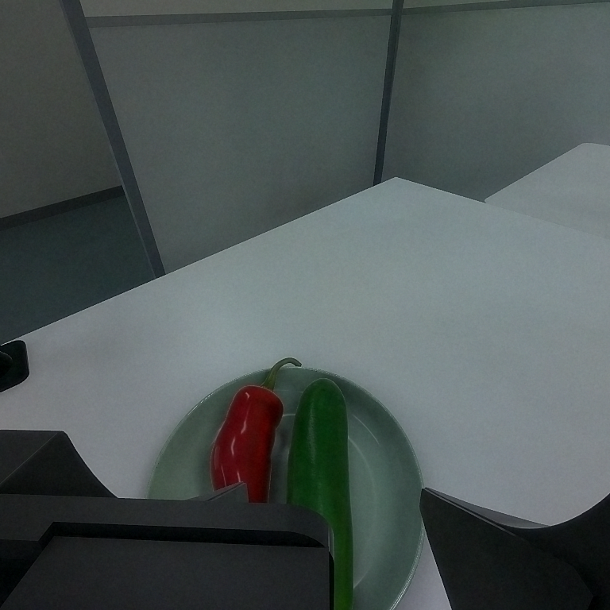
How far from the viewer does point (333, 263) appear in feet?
1.663

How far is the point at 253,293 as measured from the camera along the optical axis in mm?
458

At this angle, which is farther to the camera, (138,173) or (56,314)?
(56,314)

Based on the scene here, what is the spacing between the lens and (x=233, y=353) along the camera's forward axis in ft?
1.236

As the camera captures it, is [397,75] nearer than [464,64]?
No

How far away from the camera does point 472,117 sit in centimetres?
112.3

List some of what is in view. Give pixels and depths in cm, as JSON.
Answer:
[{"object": "red chili pepper", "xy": [246, 465], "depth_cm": 23.3}]

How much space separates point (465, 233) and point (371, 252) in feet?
0.559

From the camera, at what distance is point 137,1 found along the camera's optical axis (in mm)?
711

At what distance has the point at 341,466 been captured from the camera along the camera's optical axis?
233mm

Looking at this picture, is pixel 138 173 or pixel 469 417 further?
pixel 138 173

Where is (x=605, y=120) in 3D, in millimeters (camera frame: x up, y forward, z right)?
(493, 899, 803)

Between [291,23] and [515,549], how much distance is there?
1196 mm

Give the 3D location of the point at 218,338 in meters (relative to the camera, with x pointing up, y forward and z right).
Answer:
(-0.040, 0.395, -0.101)

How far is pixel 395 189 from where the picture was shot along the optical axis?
0.712m

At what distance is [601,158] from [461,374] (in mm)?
874

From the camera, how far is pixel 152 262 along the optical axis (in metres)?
1.003

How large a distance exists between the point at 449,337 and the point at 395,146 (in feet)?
3.994
